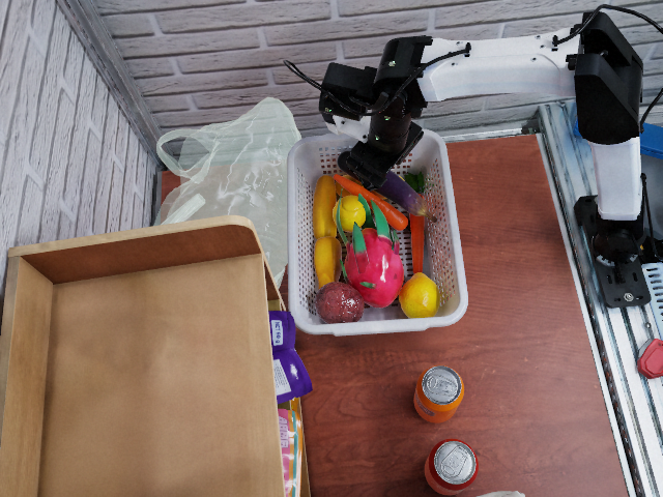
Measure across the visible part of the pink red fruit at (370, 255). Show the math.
Actual size ~ 19.0 cm
Edge pixels: (361, 194), (378, 307)
Size in the image = sqrt((378 - 361)**2 + (307 - 194)**2) = 114 px
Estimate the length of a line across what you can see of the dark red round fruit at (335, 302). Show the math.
Actual size ~ 7.5 cm
Edge pixels: (314, 304), (363, 300)
Size in the image = sqrt((363 - 314)**2 + (304 - 300)**2) = 49 px
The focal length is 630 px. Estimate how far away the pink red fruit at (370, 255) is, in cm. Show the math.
Distance = focal length * actual size / size in the image = 630 * 19.0 / 114 = 105.0 cm
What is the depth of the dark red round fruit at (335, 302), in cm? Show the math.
Distance = focal length * actual size / size in the image = 630 * 7.5 / 49 = 96.4 cm
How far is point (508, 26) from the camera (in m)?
0.99
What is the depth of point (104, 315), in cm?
72.0
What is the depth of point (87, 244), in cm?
67.2
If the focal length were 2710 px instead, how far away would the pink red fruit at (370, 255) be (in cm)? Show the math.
Distance = focal length * actual size / size in the image = 2710 * 19.0 / 114 = 451.7 cm
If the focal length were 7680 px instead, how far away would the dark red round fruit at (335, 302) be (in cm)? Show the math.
Distance = focal length * actual size / size in the image = 7680 * 7.5 / 49 = 1175.5 cm
